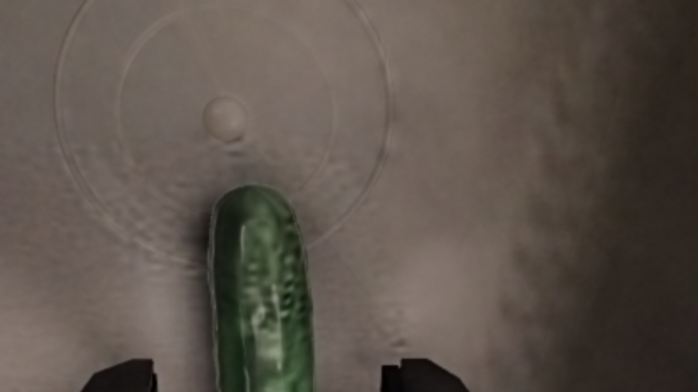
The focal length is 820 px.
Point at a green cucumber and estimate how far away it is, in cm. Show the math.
Location: (251, 352)
Edges: (214, 336), (312, 329)
Apparent span = √((312 - 214)² + (336 - 329)²) = 98 px
Actual span ≈ 1.8 cm
Distance = focal length · actual span / apparent span = 820 · 1.8 / 98 = 15.1 cm
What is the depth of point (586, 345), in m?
0.155
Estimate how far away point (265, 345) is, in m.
0.147
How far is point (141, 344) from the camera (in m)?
0.168
